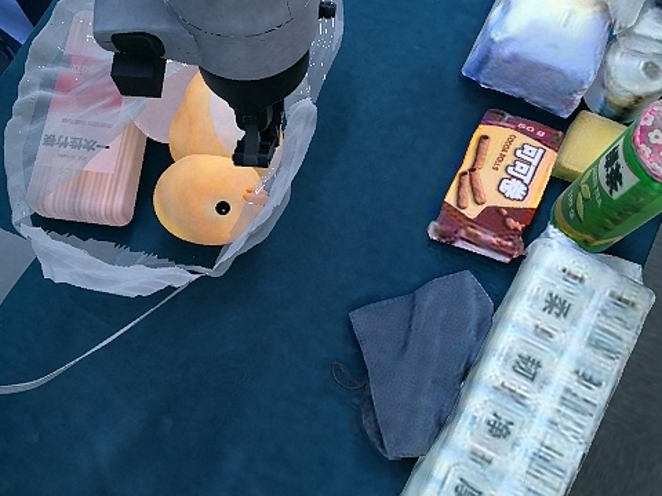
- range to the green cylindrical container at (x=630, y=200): 582 millimetres
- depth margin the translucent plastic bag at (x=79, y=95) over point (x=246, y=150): 205 millimetres
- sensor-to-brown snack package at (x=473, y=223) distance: 711 millimetres
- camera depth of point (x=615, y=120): 753 millimetres
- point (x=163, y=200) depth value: 648 millimetres
